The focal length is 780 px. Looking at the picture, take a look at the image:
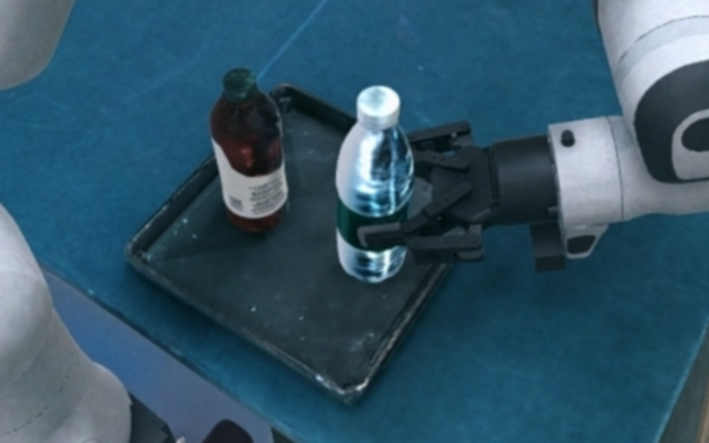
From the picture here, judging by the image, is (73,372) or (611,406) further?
(611,406)

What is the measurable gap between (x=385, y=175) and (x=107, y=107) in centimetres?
44.1

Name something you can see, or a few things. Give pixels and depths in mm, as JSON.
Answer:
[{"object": "dark brown bottle", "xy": [258, 126], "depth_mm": 693}, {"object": "clear plastic bottle", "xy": [389, 176], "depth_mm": 631}]

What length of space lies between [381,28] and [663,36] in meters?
0.49

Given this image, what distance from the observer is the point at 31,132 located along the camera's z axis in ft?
2.93

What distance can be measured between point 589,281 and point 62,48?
2.264 feet

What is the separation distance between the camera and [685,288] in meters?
0.79

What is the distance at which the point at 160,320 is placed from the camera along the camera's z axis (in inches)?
29.82

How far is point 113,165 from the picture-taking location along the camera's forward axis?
34.10 inches

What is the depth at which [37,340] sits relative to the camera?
0.38 meters

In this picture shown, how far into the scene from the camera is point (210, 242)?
80.6cm

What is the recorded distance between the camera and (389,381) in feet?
2.38

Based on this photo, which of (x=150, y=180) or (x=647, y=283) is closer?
(x=647, y=283)

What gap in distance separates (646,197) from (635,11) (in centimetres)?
14.5

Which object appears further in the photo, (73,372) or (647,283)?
(647,283)

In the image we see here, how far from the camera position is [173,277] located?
782mm

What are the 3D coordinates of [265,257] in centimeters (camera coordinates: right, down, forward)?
(-9.1, 3.6, 79.7)

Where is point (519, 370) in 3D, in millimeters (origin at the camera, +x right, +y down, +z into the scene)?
(151, 137, 735)
